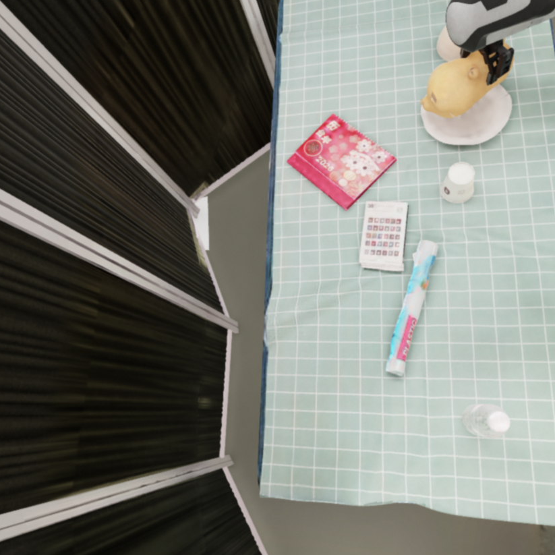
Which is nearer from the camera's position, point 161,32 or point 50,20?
point 50,20

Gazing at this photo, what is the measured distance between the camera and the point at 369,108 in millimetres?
1153

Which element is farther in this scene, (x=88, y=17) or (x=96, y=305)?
(x=88, y=17)

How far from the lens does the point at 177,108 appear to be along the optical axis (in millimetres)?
1578

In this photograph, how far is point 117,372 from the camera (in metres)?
1.082

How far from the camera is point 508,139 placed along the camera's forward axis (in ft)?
3.391

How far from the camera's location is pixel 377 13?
1232mm

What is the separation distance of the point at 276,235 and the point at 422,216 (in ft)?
1.163

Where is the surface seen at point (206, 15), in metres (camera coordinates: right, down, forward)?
(-0.211, -0.780, 1.361)

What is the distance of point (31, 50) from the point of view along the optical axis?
3.840ft

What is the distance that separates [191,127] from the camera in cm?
167.9

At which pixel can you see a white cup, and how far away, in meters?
(456,177), 0.968 meters

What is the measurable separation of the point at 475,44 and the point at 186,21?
0.939 meters

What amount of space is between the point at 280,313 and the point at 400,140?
52.2 centimetres

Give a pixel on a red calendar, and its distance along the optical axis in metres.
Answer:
(342, 151), 1.124 metres

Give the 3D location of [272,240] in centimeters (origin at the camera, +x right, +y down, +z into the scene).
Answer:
(-1.1, -9.2, 111.7)

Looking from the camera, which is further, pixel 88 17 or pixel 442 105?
pixel 88 17

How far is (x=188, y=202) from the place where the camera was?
1994mm

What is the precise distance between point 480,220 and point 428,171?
0.561 feet
